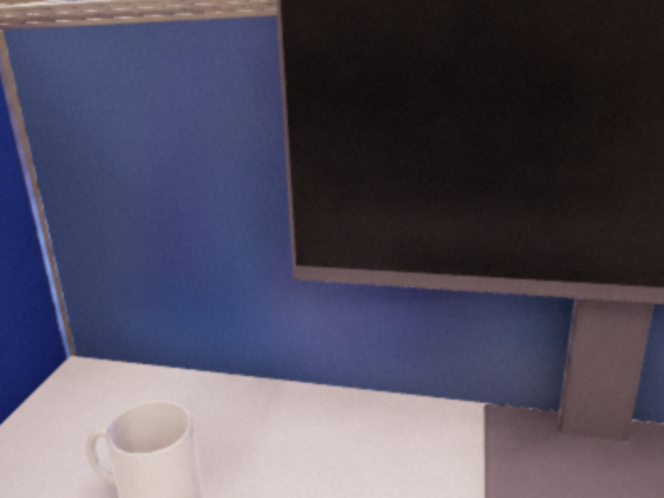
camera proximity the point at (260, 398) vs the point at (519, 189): the point at (519, 189)
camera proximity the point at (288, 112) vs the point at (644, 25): the point at (644, 25)
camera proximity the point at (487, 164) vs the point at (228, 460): the point at (487, 164)
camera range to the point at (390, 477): 65.7cm
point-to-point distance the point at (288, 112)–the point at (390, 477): 37.3cm
